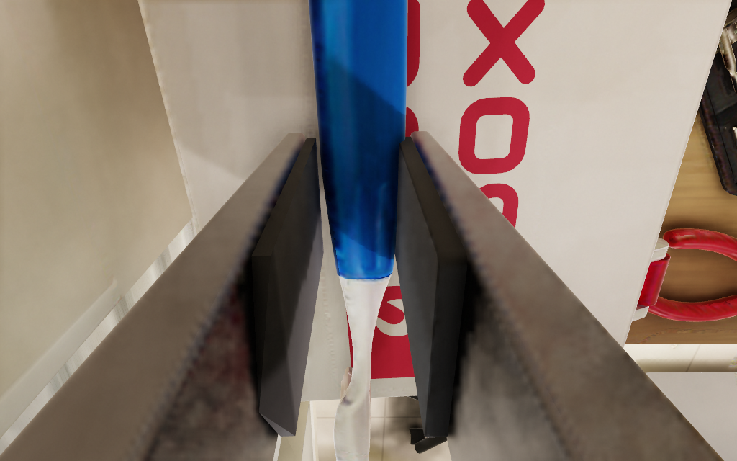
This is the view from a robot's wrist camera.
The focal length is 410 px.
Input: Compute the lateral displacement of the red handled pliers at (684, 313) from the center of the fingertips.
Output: Right by 15.8 centimetres
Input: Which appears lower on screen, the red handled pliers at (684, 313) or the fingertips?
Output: The red handled pliers at (684, 313)
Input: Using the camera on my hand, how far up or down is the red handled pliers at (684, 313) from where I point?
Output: Down by 9.0 centimetres
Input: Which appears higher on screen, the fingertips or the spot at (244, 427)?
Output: The fingertips
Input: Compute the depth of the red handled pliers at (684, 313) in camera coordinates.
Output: 19.8 centimetres
